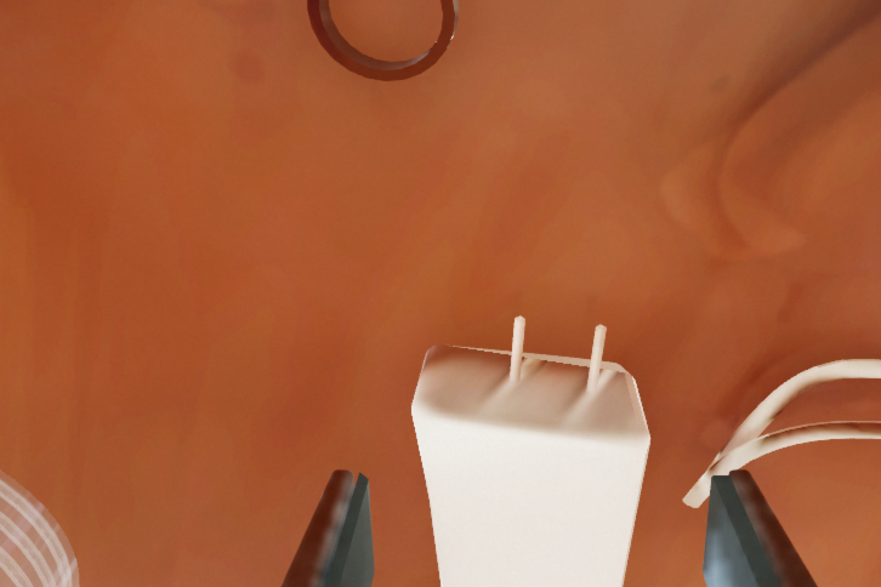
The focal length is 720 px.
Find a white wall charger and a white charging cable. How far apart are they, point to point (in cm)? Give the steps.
White wall charger: at (495, 457), depth ≈ 11.7 cm
White charging cable: at (873, 428), depth ≈ 13.0 cm
Difference across the image ≈ 6.8 cm
Depth difference = 13.0 − 11.7 = 1.3 cm
Total distance = √(difference across the image² + depth difference²) = √(6.8² + 1.3²) = 6.9 cm
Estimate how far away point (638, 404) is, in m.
0.12
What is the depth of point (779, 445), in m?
0.13
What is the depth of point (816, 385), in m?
0.13
